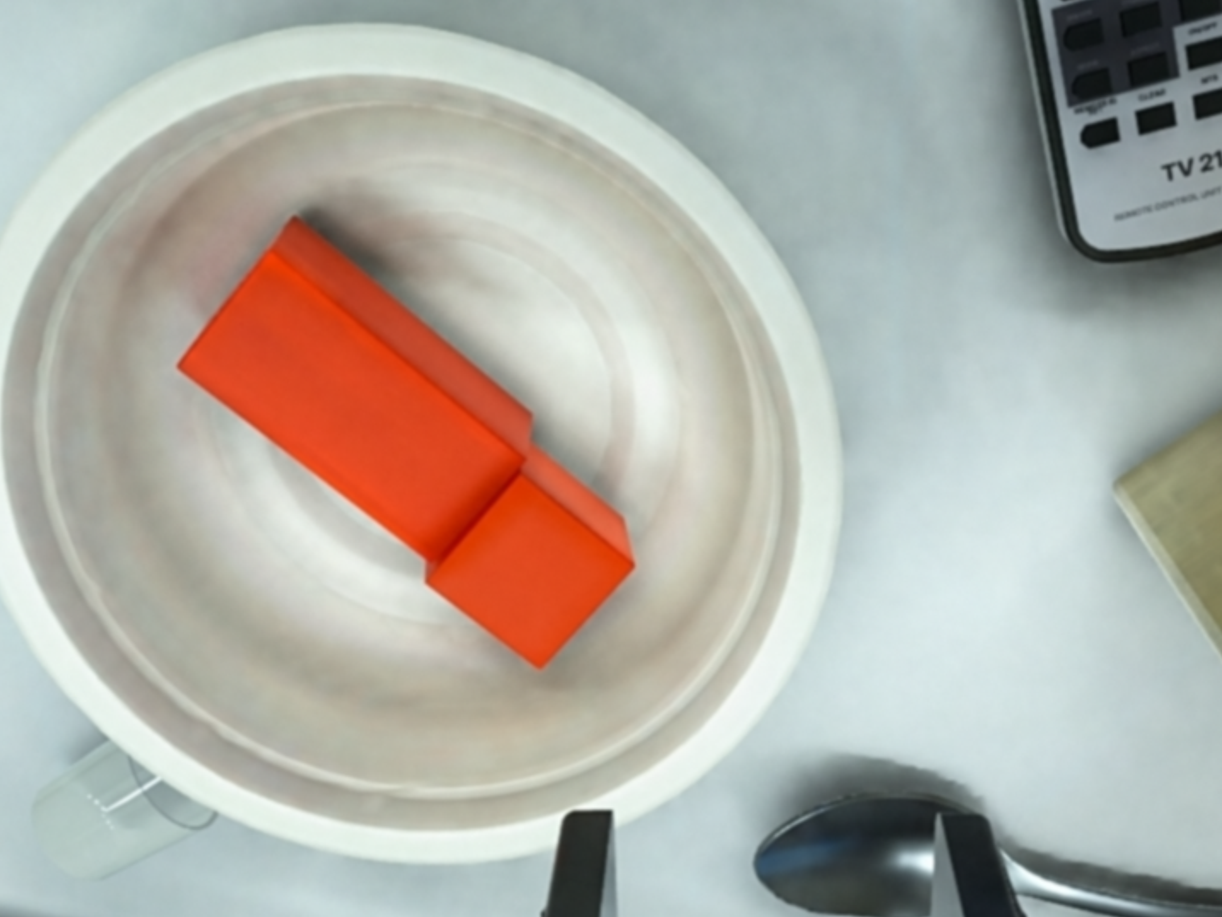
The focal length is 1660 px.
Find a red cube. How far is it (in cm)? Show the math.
Pixel: (523, 554)
Edges: (479, 511), (594, 611)
Size in pixels = sqrt((594 - 479)^2 + (611 - 511)^2) = 152 px
True size: about 3.0 cm
Depth = focal length * true size / size in pixels = 1660 * 3.0 / 152 = 32.8 cm
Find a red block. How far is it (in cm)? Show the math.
Pixel: (350, 364)
Edges: (233, 290), (492, 496)
Size in pixels = sqrt((492 - 233)^2 + (496 - 290)^2) = 331 px
True size: about 6.0 cm
Depth = focal length * true size / size in pixels = 1660 * 6.0 / 331 = 30.1 cm
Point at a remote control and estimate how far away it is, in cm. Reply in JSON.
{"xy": [1154, 31], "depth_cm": 29.7}
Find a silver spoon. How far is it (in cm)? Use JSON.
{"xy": [890, 866], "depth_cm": 39.5}
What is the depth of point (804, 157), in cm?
32.7
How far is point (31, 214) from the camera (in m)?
0.272
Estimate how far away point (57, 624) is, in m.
0.304
